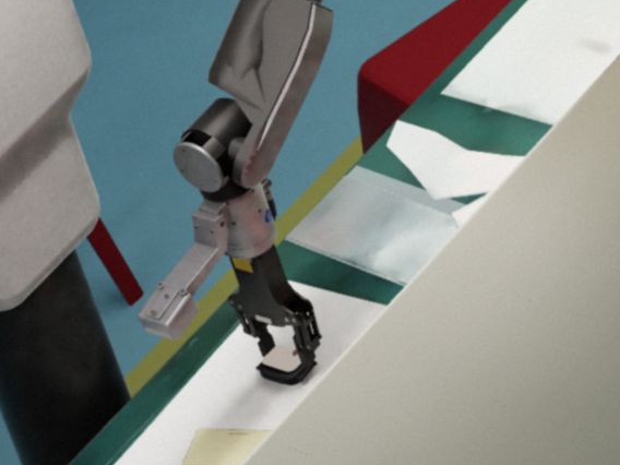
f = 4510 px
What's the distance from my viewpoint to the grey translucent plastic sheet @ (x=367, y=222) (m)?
4.66

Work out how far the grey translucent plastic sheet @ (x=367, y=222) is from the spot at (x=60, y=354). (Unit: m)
0.37

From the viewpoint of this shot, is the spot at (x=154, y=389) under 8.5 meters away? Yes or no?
yes

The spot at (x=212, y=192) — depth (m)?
4.34

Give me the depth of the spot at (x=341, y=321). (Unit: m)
4.55

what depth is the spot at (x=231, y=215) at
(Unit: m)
4.35

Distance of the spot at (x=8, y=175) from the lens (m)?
4.33

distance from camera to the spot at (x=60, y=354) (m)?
4.50

